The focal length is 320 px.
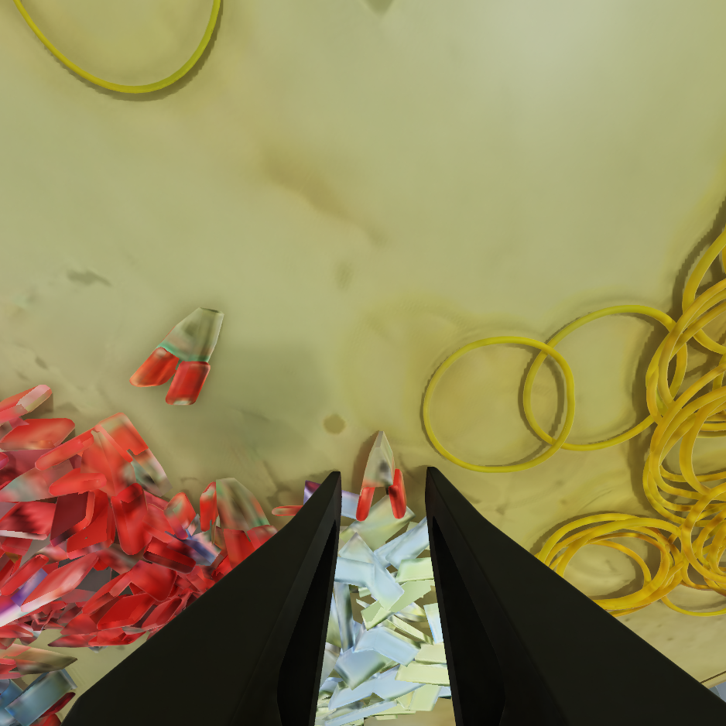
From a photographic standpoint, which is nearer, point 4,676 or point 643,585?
point 643,585

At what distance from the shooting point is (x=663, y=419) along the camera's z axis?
89 mm

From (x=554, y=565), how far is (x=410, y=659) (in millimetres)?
70

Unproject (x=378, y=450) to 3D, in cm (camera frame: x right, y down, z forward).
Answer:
(0.5, 2.5, 9.4)

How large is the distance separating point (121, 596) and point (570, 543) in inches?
6.68

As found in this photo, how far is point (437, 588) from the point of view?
0.292 ft

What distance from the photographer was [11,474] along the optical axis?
4.42 inches

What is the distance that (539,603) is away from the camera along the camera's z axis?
47 mm

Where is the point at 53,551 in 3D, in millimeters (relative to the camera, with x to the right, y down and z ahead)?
(-95, 58, 103)

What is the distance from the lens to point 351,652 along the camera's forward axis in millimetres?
134

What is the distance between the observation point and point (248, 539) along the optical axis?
11.8cm

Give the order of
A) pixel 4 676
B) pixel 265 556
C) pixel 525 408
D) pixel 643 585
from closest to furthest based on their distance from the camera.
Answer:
pixel 265 556, pixel 525 408, pixel 643 585, pixel 4 676

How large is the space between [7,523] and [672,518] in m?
0.21

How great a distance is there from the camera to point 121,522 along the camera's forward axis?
103mm

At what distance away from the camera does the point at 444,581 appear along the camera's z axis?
0.09 meters

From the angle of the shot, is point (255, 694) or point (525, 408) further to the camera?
point (525, 408)

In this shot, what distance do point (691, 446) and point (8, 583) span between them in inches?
8.24

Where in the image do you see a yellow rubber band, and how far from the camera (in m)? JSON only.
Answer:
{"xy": [548, 453], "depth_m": 0.098}
